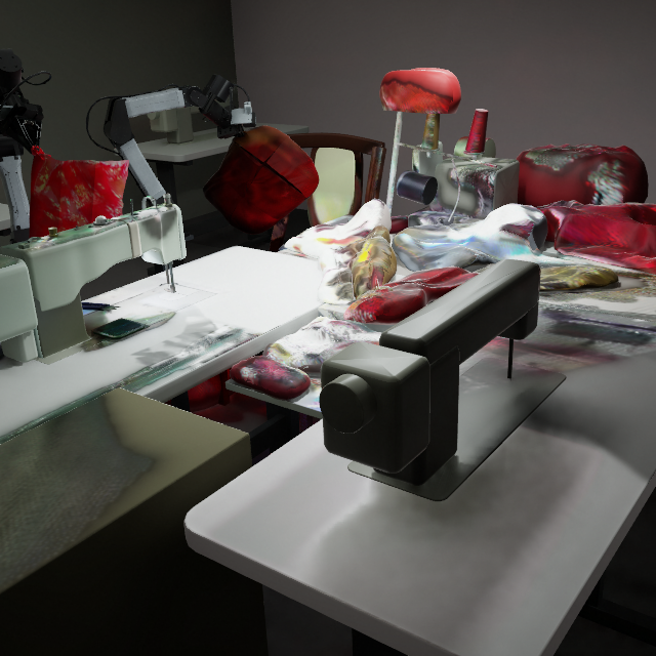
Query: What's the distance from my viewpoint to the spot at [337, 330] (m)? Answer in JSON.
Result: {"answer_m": 1.83}
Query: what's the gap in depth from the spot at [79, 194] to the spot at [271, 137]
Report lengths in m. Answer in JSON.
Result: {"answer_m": 0.75}
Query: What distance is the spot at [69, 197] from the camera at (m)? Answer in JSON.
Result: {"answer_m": 1.88}
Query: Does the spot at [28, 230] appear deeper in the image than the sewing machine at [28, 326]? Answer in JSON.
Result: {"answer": true}
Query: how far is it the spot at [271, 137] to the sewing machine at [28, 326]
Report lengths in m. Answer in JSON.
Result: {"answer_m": 1.24}
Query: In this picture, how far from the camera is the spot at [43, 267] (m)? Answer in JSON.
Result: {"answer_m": 1.68}
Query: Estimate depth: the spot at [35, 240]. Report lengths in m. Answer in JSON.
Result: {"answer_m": 1.72}
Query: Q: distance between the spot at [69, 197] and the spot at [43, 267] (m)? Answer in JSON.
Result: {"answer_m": 0.27}
